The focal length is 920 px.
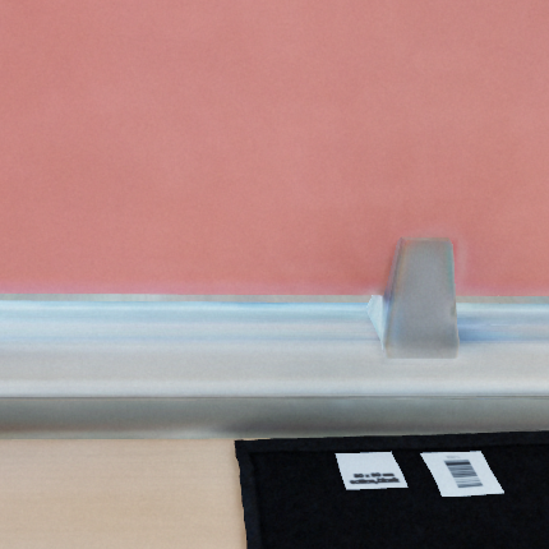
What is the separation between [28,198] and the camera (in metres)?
0.565

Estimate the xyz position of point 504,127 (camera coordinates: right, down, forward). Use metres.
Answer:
(0.143, -0.092, 0.584)

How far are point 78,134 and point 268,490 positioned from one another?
0.241 metres

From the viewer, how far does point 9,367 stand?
0.577 metres

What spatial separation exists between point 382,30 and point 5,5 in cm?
21.9

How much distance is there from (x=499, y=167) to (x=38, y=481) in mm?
344

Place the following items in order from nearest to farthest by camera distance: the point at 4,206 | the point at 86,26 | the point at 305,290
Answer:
the point at 86,26, the point at 4,206, the point at 305,290

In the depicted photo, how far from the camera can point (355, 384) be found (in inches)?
23.81

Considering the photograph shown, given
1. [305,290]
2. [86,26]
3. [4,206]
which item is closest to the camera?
[86,26]

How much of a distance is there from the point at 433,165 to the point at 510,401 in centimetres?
16.6

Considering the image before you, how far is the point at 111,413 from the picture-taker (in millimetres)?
590

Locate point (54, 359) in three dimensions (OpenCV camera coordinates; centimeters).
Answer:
(-14.0, 5.4, 58.2)

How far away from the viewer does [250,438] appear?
1.948ft

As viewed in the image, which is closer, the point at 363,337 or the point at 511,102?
the point at 511,102

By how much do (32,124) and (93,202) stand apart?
0.060m

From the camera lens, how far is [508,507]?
1.771ft

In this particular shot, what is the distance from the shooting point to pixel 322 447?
0.584 metres

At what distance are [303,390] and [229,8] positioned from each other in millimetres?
242

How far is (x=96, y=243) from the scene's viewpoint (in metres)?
0.581

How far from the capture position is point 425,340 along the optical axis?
2.004 feet

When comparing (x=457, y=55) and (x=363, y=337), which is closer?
(x=457, y=55)

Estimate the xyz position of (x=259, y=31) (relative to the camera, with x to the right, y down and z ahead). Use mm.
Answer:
(-9, -142, 542)

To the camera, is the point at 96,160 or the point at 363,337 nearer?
the point at 96,160
